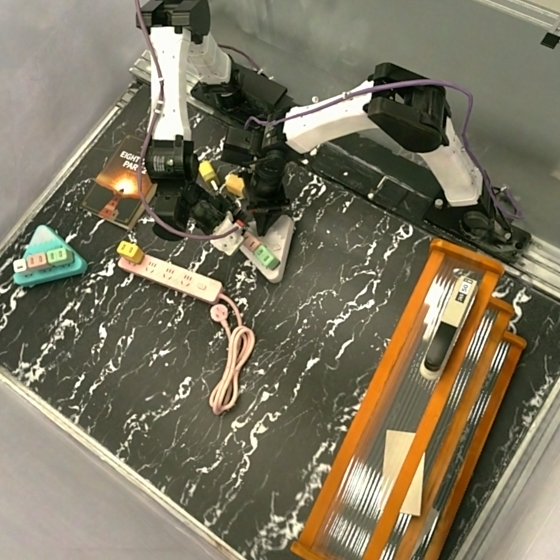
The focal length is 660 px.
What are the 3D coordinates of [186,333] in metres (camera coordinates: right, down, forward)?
(-0.189, 0.109, 1.331)

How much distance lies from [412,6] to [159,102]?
772mm

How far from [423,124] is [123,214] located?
725mm

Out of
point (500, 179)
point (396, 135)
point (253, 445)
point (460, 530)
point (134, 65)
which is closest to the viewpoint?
point (396, 135)

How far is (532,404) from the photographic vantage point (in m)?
1.18

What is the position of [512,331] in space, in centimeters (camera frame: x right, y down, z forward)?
(43.4, 9.6, 123.6)

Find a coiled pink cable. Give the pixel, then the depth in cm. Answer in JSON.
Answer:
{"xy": [235, 365], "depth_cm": 127.0}

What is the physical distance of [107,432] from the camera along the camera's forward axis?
4.205ft

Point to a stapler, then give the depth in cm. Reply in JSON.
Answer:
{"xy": [433, 360], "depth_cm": 88.9}

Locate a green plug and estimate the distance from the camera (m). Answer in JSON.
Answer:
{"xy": [59, 256], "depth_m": 1.348}

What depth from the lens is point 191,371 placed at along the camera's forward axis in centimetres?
130.1

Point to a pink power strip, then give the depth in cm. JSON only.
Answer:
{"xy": [169, 279], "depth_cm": 134.9}

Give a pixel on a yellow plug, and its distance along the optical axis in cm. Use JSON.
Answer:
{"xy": [126, 249], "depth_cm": 133.6}

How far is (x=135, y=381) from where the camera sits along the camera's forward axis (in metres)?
1.31

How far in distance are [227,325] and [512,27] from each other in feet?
3.02

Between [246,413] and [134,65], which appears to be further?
[134,65]

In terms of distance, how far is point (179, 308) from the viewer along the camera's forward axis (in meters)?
1.35

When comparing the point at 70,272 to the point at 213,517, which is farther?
the point at 70,272

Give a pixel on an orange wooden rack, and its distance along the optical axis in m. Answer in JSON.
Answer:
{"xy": [399, 424], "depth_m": 0.922}

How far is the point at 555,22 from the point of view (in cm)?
147.2

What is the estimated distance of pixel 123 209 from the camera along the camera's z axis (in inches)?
56.65

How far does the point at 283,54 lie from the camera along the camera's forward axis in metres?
1.55

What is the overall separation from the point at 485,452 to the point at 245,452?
0.43m
